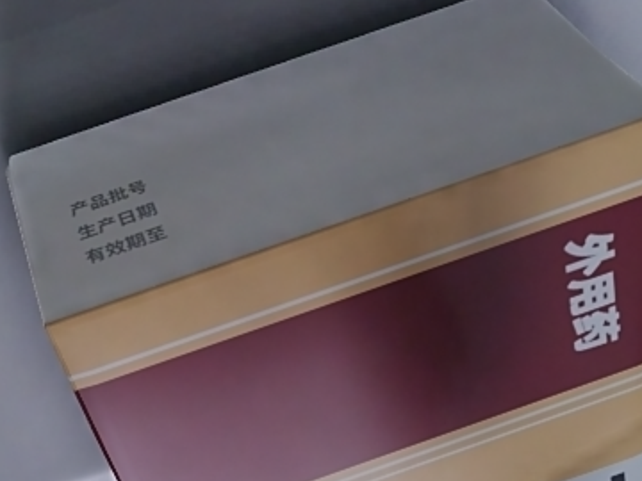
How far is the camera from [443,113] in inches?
4.97

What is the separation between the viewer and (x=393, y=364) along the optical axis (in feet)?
0.418

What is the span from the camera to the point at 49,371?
0.513 feet

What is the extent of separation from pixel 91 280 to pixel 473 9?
0.051 metres

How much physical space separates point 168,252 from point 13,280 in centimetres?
3.8

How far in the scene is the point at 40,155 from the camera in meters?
0.133

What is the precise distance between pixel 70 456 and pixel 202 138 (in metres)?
0.055

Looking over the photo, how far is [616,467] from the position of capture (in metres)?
0.145

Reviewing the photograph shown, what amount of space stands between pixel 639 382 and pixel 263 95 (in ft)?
0.162

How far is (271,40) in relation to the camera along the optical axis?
143 mm

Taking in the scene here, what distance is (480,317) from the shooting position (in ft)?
0.419

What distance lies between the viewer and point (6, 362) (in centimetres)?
15.4

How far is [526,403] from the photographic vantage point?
0.136m

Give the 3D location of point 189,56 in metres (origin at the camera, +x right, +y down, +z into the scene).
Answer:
(-0.014, -0.020, 0.141)

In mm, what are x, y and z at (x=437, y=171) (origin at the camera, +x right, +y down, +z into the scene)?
(11, -6, 120)

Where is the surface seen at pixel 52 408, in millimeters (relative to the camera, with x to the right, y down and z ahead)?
(-34, 21, 159)

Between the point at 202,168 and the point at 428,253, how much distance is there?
0.024 metres
